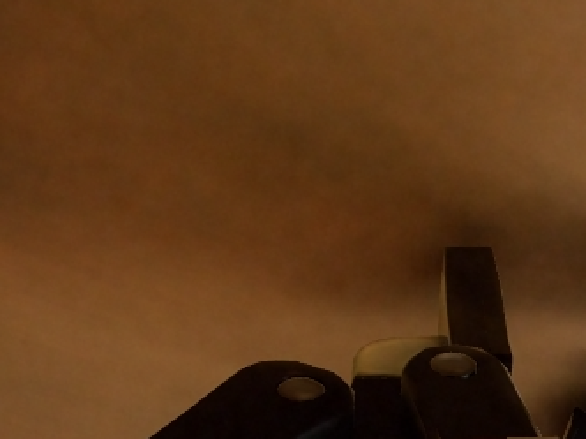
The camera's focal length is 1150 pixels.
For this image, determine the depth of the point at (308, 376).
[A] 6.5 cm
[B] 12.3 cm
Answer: B
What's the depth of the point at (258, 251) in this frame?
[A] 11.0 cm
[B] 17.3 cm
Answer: B
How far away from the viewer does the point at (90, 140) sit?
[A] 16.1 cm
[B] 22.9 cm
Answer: A
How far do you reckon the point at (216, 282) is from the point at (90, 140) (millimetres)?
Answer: 31 mm
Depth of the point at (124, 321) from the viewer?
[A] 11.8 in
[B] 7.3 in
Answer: B
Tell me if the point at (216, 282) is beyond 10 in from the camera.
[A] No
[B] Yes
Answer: A
